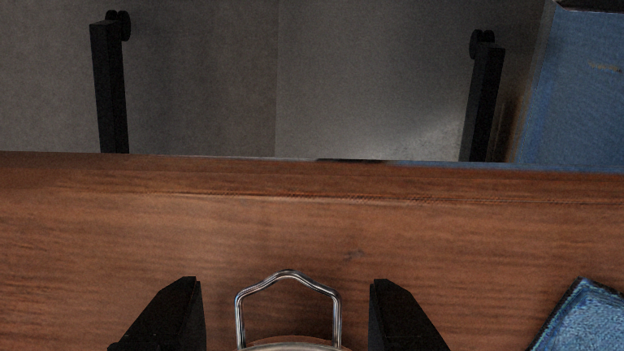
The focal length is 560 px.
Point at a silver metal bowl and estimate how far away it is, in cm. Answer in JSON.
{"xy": [305, 343], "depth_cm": 18.4}
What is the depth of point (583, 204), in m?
0.198
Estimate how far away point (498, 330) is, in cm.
21.8
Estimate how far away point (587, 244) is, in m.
0.204
